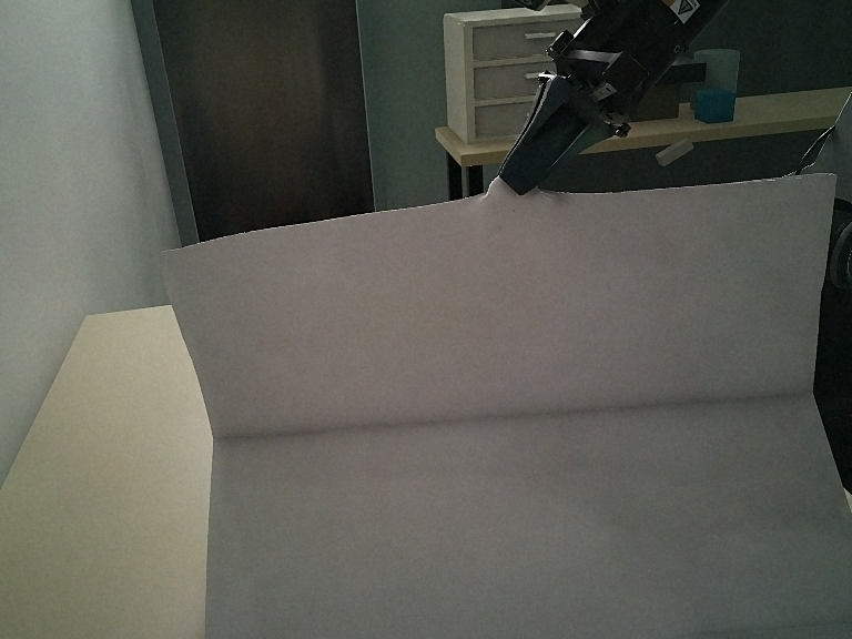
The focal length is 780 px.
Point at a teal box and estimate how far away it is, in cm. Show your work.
Location: (719, 112)
Endpoints: (714, 90), (714, 123)
Size in pixels = 123 − 90 = 33 px
Actual size ≈ 7.0 cm
Distance = focal length × actual size ÷ size in pixels = 780 × 7.0 ÷ 33 = 165.5 cm
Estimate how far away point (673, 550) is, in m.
0.539
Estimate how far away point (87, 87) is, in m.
1.196
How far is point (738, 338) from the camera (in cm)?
58.5
